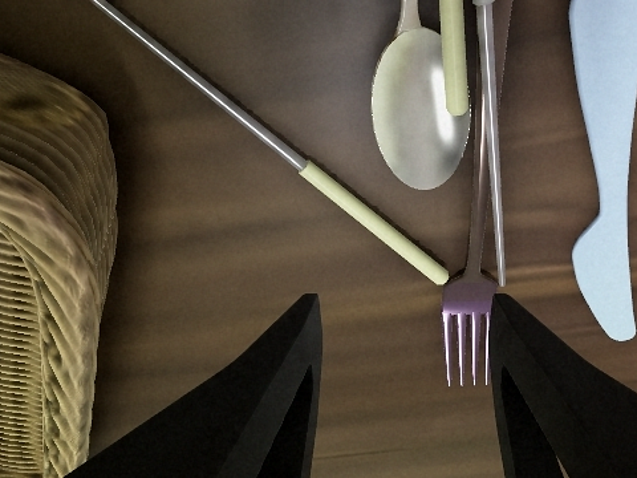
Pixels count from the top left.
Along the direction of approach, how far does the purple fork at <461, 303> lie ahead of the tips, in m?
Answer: 0.104
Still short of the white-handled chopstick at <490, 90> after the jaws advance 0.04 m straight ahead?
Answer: Yes
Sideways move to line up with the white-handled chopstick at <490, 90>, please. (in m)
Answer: right 0.027
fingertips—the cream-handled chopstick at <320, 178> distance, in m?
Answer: 0.098
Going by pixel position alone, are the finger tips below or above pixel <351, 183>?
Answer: Below
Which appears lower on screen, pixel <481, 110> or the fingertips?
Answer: The fingertips
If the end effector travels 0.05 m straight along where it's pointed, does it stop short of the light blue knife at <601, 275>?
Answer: Yes
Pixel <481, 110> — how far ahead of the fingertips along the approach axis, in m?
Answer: 0.087
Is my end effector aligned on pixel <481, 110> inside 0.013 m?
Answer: No
